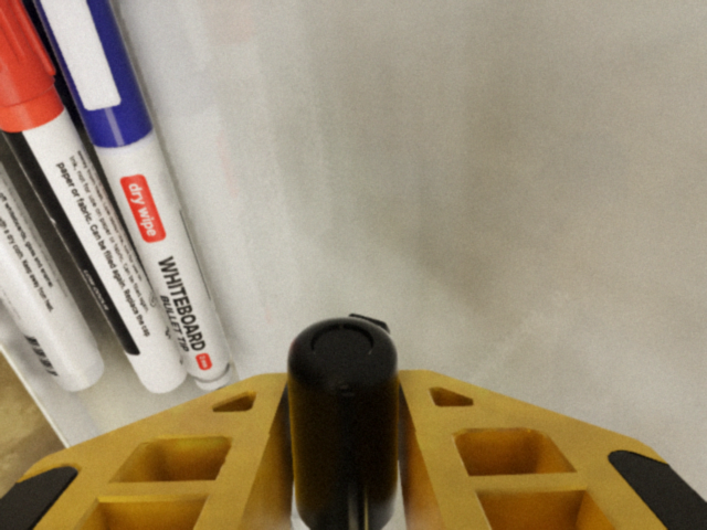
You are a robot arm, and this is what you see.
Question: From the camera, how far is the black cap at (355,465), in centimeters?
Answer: Roughly 8.5 centimeters.

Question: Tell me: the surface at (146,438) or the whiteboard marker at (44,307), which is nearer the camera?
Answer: It's the surface at (146,438).

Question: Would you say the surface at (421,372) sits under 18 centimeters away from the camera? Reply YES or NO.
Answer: YES

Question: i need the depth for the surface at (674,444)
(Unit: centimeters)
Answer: Close to 9.3 centimeters.

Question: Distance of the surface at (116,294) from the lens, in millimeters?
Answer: The camera is 175 millimeters from the surface at (116,294).

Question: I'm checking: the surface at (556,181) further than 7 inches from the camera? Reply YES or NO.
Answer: NO

